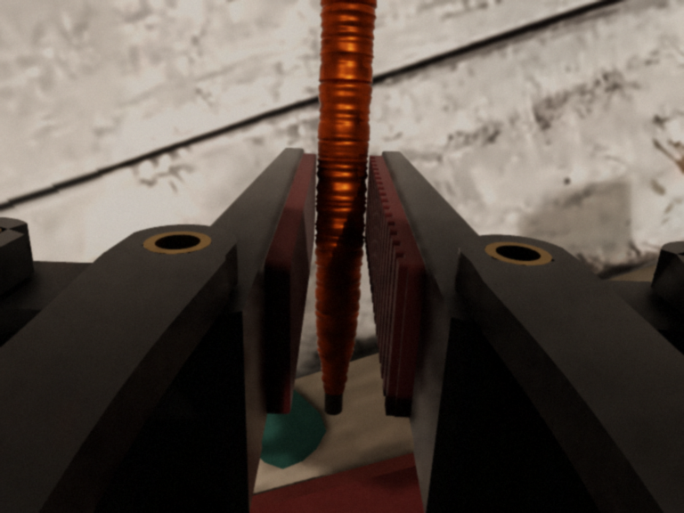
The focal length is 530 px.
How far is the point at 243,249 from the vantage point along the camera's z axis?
0.061 metres

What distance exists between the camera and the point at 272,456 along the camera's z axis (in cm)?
49.1

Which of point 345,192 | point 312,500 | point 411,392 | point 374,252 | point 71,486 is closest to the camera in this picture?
point 71,486

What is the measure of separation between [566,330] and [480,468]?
0.89 inches

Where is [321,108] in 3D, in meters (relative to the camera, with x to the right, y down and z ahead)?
(-0.005, -0.033, 0.119)

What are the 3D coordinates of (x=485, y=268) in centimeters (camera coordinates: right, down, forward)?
(1.2, 0.1, 4.5)

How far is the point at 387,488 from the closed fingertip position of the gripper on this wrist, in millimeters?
415

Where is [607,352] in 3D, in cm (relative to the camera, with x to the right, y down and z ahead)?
(1.7, 0.6, 3.3)

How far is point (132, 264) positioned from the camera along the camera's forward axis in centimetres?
4.3

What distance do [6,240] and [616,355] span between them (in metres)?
0.050

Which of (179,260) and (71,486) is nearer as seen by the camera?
(71,486)

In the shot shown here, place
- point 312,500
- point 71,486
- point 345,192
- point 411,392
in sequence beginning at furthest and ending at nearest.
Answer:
point 312,500 → point 345,192 → point 411,392 → point 71,486

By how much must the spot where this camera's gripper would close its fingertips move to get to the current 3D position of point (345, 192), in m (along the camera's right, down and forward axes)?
(0.001, -0.001, -0.006)

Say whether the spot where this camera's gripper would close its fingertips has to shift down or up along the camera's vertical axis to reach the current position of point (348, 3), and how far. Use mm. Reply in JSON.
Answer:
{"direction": "up", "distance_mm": 40}

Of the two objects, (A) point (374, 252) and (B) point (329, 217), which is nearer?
(A) point (374, 252)

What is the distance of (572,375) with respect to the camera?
30 millimetres

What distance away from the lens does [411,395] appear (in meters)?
0.066

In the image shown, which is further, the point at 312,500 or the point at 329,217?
the point at 312,500

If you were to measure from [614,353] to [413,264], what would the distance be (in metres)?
0.030

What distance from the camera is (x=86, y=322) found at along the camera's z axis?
0.112 feet

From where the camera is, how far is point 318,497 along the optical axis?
47.5 cm

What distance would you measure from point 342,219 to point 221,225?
5.5cm

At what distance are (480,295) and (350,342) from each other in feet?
0.294

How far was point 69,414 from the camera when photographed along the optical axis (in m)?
0.026

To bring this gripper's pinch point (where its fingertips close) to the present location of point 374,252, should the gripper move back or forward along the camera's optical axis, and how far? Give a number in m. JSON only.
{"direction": "back", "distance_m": 0.026}

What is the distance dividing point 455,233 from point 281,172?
42 mm

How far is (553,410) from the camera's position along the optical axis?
0.031m
